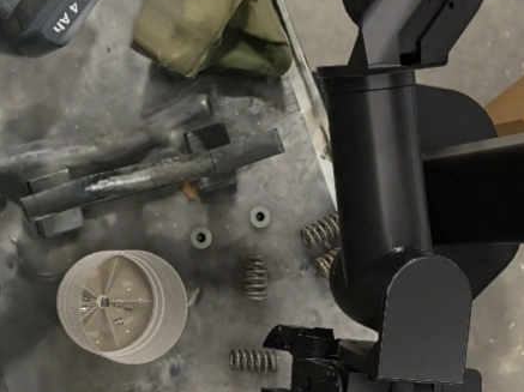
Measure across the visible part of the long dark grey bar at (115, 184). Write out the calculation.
True size ≈ 28.5 cm
Edges: (24, 213), (279, 134)
Size in pixels = √((279 - 24)² + (213 - 134)²) = 267 px
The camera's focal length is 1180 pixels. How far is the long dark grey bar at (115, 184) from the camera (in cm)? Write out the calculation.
Depth = focal length · true size / size in pixels = 1180 · 28.5 / 267 = 126.0 cm
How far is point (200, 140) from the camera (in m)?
1.37
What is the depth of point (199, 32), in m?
1.33
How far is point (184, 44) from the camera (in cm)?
132.8
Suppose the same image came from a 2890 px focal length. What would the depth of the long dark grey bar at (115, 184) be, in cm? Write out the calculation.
Depth = focal length · true size / size in pixels = 2890 · 28.5 / 267 = 308.5 cm
